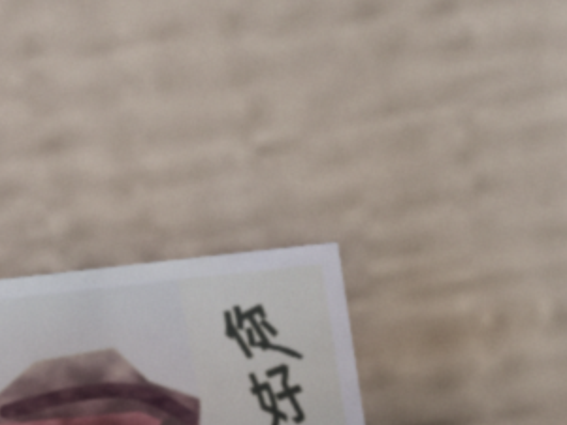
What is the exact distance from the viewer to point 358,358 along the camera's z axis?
0.470 feet

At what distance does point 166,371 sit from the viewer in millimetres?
141

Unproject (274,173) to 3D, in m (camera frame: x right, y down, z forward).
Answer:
(-0.002, -0.006, 0.137)

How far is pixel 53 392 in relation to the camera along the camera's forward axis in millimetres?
143

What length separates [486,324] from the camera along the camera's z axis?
0.141m

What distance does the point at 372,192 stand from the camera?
0.137 meters

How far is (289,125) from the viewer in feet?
0.443

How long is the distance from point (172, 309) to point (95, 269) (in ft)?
0.048

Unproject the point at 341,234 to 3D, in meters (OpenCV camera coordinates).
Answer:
(0.010, 0.004, 0.139)

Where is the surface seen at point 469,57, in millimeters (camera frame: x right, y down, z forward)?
(30, -25, 132)

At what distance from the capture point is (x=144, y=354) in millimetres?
140

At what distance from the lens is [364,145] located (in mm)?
135

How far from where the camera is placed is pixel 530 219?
0.137 metres
